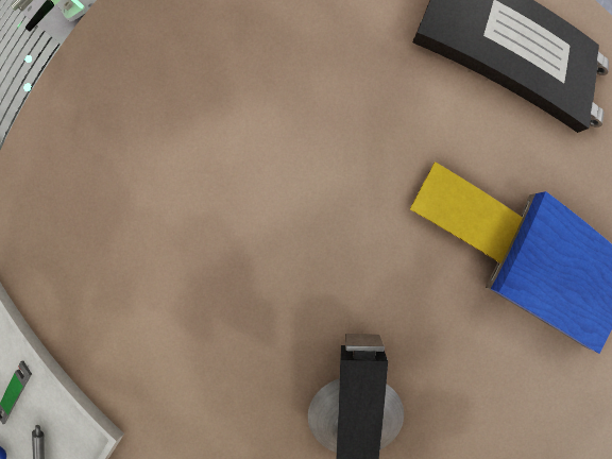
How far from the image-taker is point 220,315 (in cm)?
19.2

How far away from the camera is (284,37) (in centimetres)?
19.1

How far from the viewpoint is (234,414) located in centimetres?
19.0

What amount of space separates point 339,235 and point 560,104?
15.7cm

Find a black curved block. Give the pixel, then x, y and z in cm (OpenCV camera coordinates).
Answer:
(517, 50), at (12.3, -11.0, 16.0)

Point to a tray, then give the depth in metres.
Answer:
[48,402], 0.203 metres

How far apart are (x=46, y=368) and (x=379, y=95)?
29.6cm

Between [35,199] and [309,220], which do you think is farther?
[35,199]

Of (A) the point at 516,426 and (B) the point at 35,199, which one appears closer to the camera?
(A) the point at 516,426

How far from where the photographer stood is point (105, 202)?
0.20 meters

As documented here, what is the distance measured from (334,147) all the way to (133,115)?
133 mm

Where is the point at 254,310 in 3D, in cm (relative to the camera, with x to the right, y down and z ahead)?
(-2.9, 4.5, 18.9)

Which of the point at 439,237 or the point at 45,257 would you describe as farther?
the point at 45,257

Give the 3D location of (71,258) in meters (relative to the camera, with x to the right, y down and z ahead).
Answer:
(-0.165, 0.018, 0.204)

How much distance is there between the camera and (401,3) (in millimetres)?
184

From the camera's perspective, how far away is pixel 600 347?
147 millimetres

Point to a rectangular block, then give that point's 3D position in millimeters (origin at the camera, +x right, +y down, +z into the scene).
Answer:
[588, 303], at (162, 42, 149)

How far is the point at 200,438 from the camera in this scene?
192 millimetres

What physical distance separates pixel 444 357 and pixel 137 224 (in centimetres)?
20.0

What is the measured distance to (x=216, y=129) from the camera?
0.636ft
